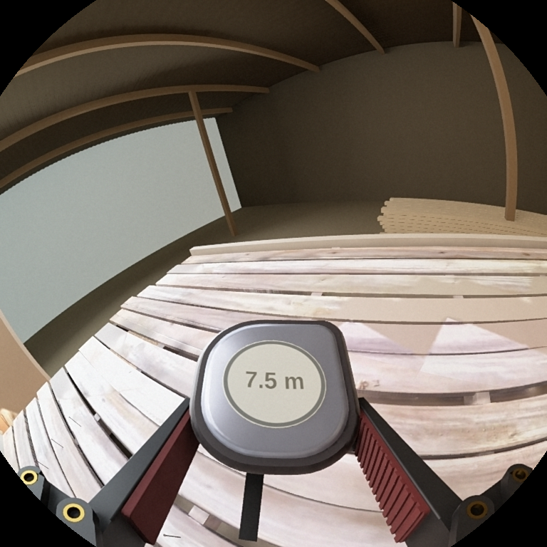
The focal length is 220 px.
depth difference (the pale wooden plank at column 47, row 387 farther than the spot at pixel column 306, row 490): 20.0 centimeters.
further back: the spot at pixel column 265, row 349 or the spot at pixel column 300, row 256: The spot at pixel column 300, row 256.
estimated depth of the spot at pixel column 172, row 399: 32.8 centimeters.
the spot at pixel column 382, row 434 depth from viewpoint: 6.1 centimeters.
